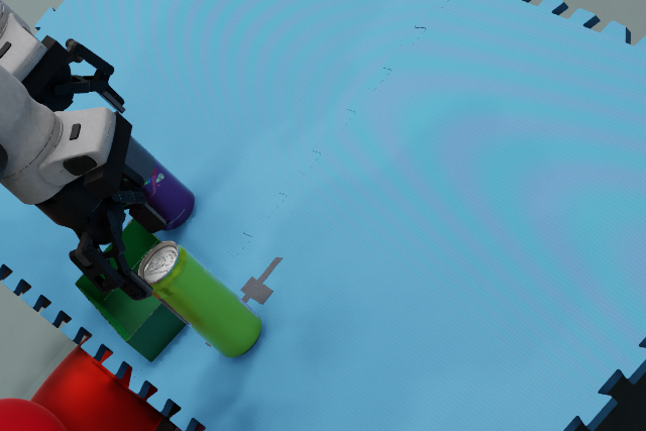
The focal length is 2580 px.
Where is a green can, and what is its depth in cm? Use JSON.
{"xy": [208, 295], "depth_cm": 268.5}
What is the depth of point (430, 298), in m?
2.59
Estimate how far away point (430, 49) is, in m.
2.86
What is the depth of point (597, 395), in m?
2.38
